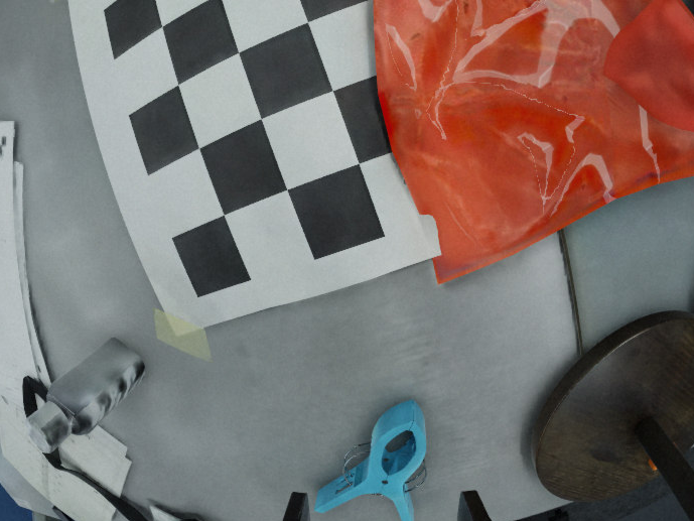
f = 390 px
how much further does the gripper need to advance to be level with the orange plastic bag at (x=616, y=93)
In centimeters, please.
1.2 centimeters
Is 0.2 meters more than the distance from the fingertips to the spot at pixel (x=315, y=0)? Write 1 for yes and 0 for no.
0
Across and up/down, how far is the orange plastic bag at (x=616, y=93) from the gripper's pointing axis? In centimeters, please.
right by 11.7 centimeters; up by 18.9 centimeters
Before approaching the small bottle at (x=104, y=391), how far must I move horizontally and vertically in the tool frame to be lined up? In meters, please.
left by 0.180 meters; up by 0.020 meters
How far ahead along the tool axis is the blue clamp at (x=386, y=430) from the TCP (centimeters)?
7.3 centimeters
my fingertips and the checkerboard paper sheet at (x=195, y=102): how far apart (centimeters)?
22.3 centimeters
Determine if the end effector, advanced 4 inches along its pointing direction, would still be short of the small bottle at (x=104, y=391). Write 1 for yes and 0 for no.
0
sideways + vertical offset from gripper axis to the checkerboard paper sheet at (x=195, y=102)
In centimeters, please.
left by 10.4 centimeters; up by 19.2 centimeters
